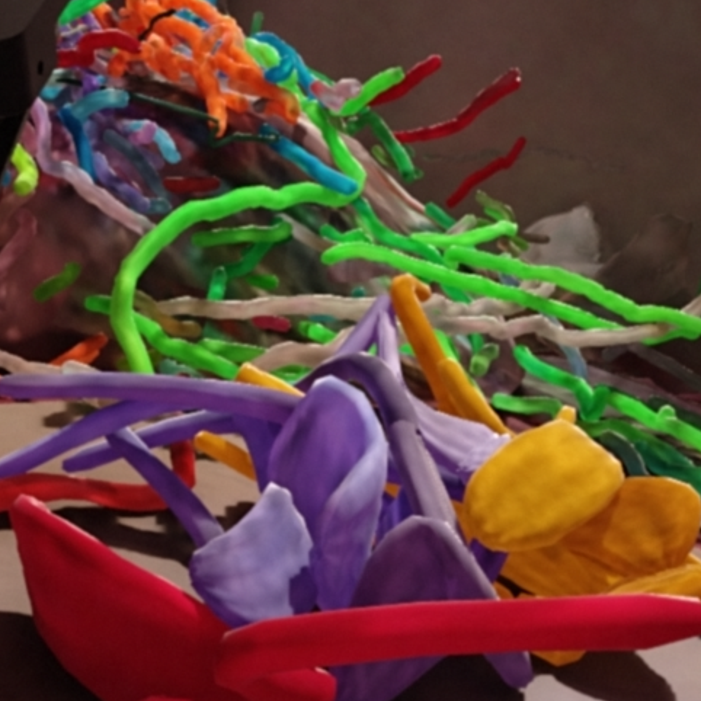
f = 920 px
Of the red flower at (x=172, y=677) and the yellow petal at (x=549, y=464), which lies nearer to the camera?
The red flower
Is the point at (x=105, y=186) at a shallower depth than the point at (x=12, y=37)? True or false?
False
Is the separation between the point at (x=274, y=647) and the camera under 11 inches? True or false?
True
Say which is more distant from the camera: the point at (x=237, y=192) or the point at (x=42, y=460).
The point at (x=237, y=192)
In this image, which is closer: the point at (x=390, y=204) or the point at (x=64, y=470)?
The point at (x=64, y=470)
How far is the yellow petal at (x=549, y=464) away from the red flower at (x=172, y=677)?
3.1 inches
